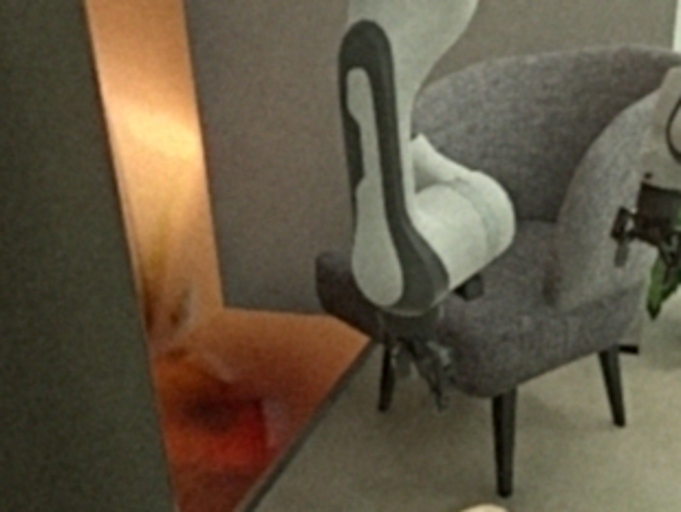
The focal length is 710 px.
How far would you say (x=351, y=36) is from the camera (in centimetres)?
59.9

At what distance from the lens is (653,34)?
5.809ft

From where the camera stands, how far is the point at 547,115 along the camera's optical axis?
1772mm

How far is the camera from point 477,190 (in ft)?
2.235

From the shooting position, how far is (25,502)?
1088mm

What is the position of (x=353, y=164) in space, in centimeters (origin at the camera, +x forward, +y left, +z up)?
(63.1, -1.9, 7.4)

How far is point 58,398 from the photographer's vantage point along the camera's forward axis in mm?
1009

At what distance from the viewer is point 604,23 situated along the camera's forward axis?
1.806 meters

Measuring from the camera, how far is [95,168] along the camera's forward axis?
994 mm

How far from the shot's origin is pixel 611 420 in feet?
5.525

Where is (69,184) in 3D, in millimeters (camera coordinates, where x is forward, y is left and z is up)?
(957, 331, 80)
